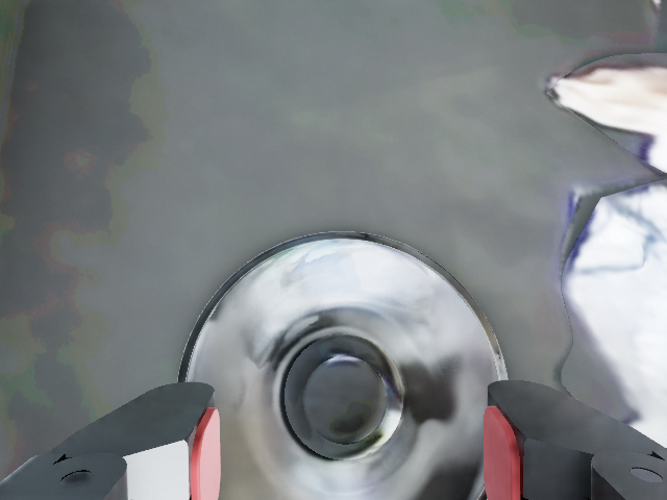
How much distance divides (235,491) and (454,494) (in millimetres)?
117

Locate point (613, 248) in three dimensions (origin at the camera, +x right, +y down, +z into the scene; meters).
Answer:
(0.176, -0.001, 0.254)

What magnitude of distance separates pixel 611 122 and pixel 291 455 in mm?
298

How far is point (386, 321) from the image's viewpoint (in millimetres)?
230

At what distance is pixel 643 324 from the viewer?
0.813ft

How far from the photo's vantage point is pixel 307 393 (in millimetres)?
197

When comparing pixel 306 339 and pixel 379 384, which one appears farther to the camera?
pixel 306 339

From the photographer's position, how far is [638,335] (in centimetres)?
24.6

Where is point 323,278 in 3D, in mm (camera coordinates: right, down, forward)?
(-6, 17, 239)

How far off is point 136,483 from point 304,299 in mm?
137

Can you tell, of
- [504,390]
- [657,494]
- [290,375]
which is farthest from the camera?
[290,375]

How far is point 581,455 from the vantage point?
0.345ft

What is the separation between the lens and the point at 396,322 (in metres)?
0.231

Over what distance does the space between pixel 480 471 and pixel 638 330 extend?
13.1cm

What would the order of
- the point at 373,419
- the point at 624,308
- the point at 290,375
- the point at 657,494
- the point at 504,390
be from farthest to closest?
the point at 624,308, the point at 290,375, the point at 373,419, the point at 504,390, the point at 657,494

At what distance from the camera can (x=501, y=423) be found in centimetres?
12.5

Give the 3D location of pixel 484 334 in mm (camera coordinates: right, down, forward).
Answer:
(88, 50, 237)

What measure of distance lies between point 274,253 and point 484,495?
7.19 inches

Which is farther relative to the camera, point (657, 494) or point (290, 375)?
point (290, 375)

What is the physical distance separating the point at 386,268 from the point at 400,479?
114 mm

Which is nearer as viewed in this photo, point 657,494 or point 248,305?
point 657,494

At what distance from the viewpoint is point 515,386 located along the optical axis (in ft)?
0.491

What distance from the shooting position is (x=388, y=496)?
21.0 cm
